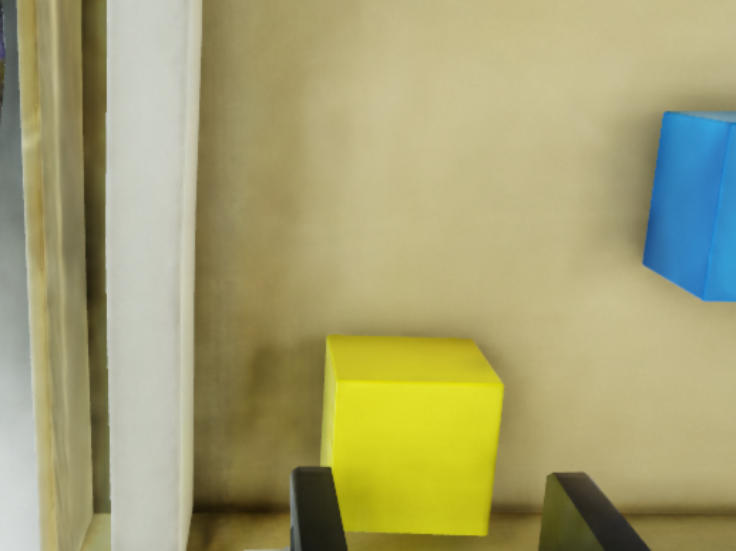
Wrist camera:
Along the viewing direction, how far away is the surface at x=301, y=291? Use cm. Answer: 19.8 centimetres.
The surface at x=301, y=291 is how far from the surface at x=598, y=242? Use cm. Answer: 5.8 centimetres.
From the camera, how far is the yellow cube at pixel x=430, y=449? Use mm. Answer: 177 millimetres.
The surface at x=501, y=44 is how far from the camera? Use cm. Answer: 19.2 centimetres.
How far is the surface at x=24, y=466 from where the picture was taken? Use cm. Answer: 20.3 centimetres.
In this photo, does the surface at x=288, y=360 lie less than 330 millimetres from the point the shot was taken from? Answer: Yes.
